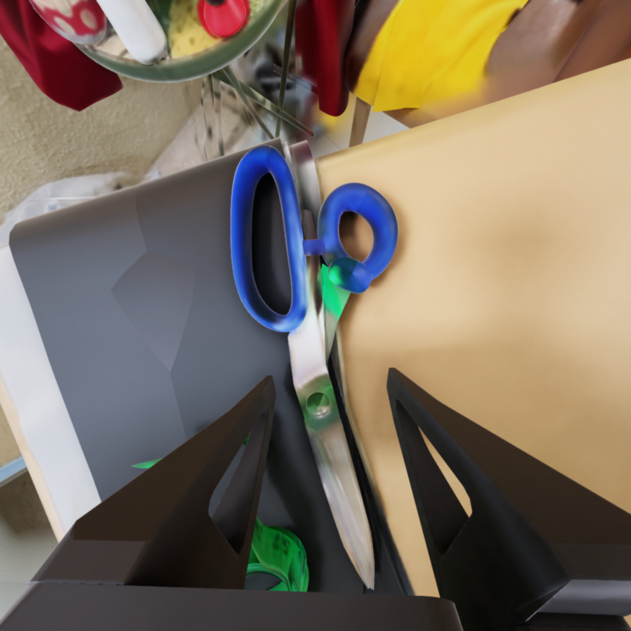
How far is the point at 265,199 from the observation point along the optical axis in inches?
4.65

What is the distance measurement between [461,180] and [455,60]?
0.626 m

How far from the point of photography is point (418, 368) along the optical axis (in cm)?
13.1

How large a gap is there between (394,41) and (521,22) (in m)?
0.264

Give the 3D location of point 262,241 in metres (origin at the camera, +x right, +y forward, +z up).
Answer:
(-0.030, 0.120, 0.041)

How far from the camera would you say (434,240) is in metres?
0.123

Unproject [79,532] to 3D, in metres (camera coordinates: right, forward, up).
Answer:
(-0.045, 0.040, -0.041)

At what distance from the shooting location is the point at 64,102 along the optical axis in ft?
1.444

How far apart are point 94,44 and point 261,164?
0.522 meters

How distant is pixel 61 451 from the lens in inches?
5.78

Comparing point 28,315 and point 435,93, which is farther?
point 435,93

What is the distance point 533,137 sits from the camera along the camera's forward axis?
11.6 centimetres

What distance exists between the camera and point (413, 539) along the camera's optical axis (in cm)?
14.1

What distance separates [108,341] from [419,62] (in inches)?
29.28

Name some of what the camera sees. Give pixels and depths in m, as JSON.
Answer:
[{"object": "dark red cloth", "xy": [329, 39], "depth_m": 0.416}, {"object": "white thread cone", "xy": [136, 18], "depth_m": 0.286}]

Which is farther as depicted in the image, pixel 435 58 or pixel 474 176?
pixel 435 58

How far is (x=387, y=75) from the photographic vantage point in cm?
47.1
